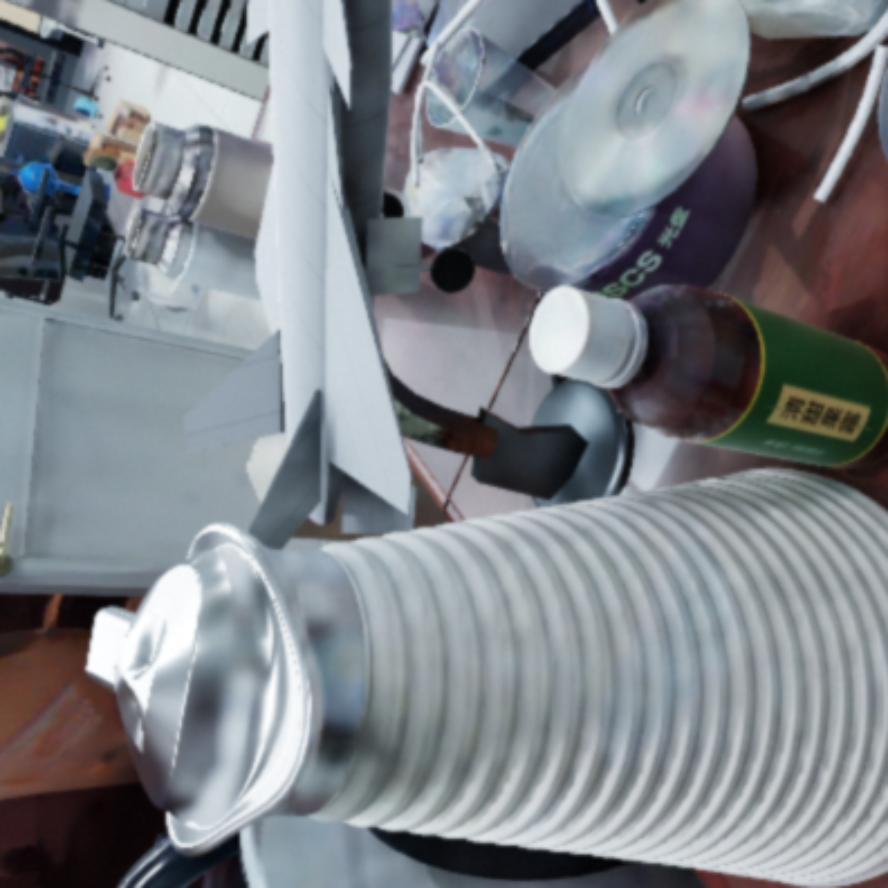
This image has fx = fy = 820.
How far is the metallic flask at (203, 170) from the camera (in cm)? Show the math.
Physical size ≈ 7.1 cm
Edges: (190, 219), (216, 128)
Size in pixels = √((216 − 190)² + (219 − 128)²) = 95 px
Depth = focal length × physical size ÷ size in pixels = 820 × 7.1 ÷ 95 = 61.3 cm
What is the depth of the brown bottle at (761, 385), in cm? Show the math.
Physical size ≈ 5.3 cm
Edges: (746, 452), (778, 314)
Size in pixels = √((778 − 746)² + (452 − 314)²) = 142 px
Depth = focal length × physical size ÷ size in pixels = 820 × 5.3 ÷ 142 = 30.6 cm
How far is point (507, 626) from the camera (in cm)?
22.6
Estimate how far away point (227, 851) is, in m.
0.370
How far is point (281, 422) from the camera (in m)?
0.449
